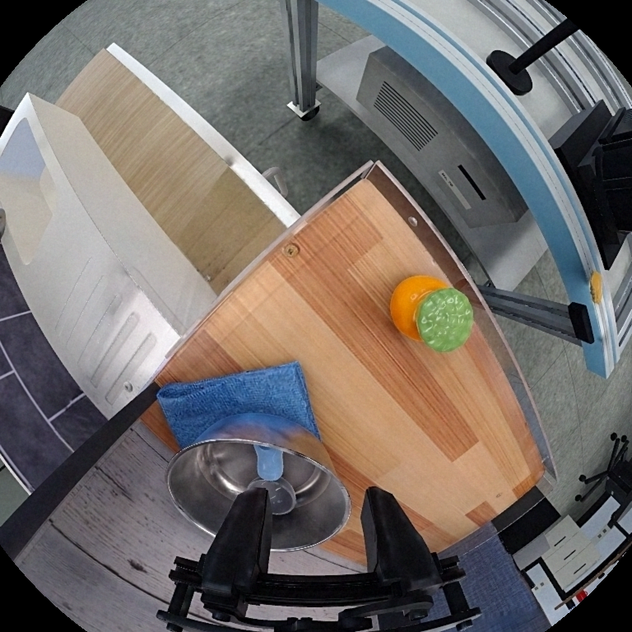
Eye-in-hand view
Input: depth check: the point at x=345, y=171 vs the point at x=546, y=123, which is farther
Output: The point at x=345, y=171.
Input: Distance to the point at x=523, y=311 exceeds distance to the point at x=191, y=465 by how much?
Output: 22.0 centimetres.
Input: How distant is the point at x=435, y=143 from the point at x=273, y=390?
Output: 43.8 centimetres.
Input: Tell which is farther away: the point at x=435, y=143 or the point at x=273, y=390.
Output: The point at x=435, y=143.
Input: The point at x=236, y=378 is less than 31 centimetres from camera, true? Write 1 for yes and 0 for no.
Output: 1
